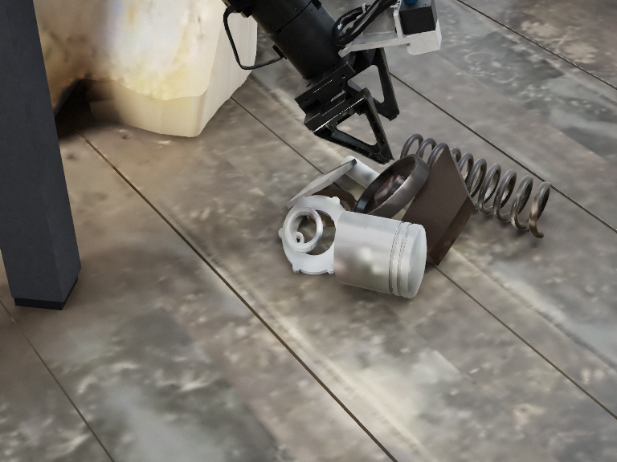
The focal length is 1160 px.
Please report the distance between the lens and the pulley located at <384, 200>.
[A] 10.0 inches
[B] 95.5 inches
[C] 45.0 inches
[D] 21.2 inches
C

Under 30 inches from the camera, the toothed washer located at <294, 218>?
[A] Yes
[B] No
B

More than 50 inches between the camera and the piston located at <357, 257>?
[A] Yes
[B] No
B

how far away is the grey flat plate located at <315, 186> from the camera in this shot
[A] 28.5 inches
[B] 47.1 inches
B

